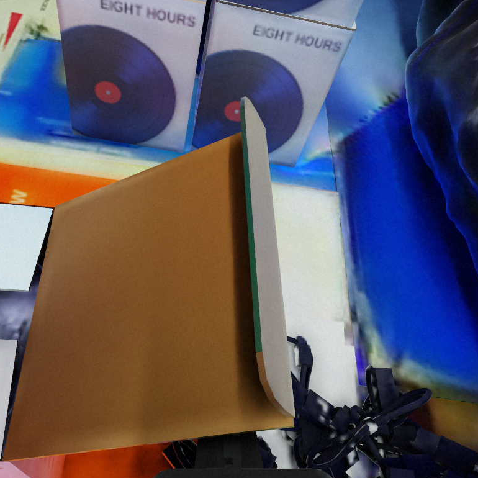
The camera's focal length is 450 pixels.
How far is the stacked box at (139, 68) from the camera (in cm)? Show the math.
Real size ≈ 9.2 cm
Endpoints: (64, 68), (196, 68)
Apparent size = 196 − 64 = 132 px
Distance from the camera = focal length × real size ÷ apparent size = 450 × 9.2 ÷ 132 = 31.4 cm
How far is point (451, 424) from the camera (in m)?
0.296
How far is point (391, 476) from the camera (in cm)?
21.7
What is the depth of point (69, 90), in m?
0.331
